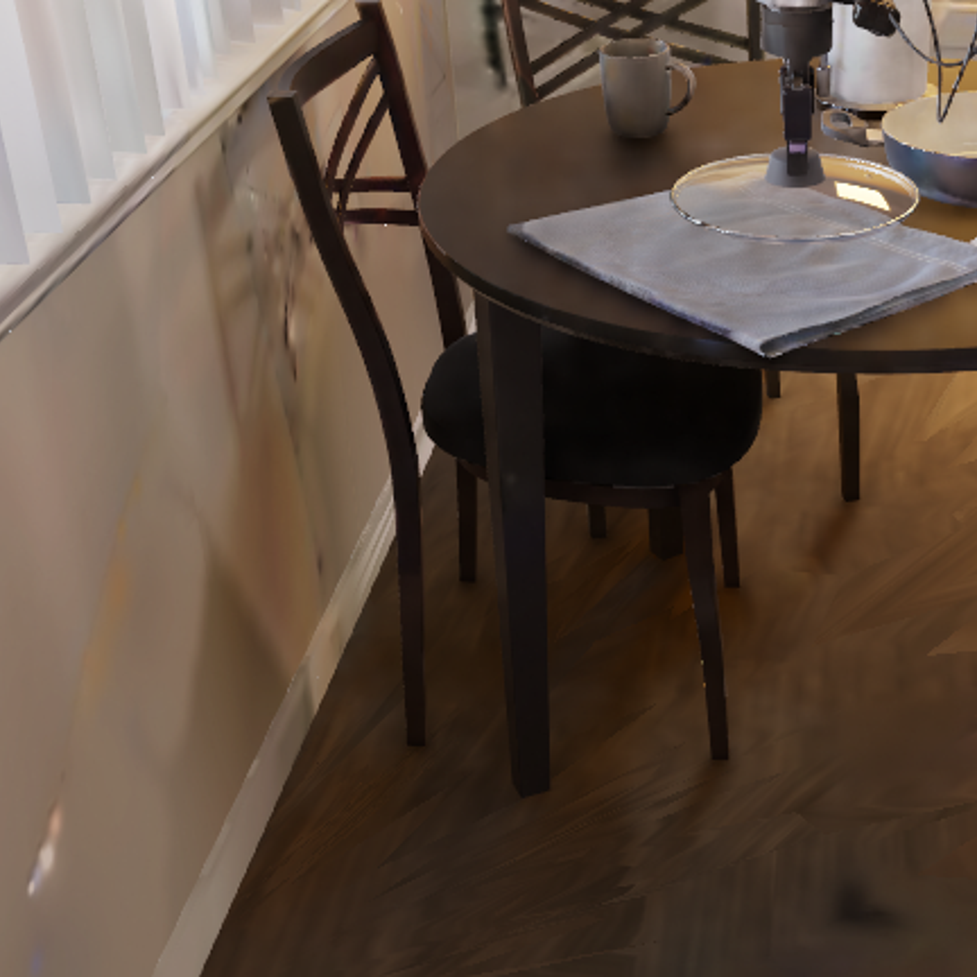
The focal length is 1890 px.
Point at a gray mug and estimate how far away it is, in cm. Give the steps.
Position in the image: (627, 82)
Edge pixels: (647, 39), (647, 137)
Size in the image = 137 − 39 = 98 px
Physical size ≈ 13.1 cm
Distance from the camera = focal length × physical size / size in the image = 1890 × 13.1 / 98 = 252.6 cm
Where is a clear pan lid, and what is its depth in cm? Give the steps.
Position in the image: (774, 200)
Edge pixels: (669, 195), (920, 195)
Size in the image = 920 − 669 = 251 px
Physical size ≈ 26.9 cm
Distance from the camera = focal length × physical size / size in the image = 1890 × 26.9 / 251 = 202.6 cm
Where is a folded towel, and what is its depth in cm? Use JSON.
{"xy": [889, 274], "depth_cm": 193.7}
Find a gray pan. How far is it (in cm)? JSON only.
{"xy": [969, 166], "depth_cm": 207.7}
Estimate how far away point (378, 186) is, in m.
2.511
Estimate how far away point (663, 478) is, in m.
2.254
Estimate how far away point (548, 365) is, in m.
2.466
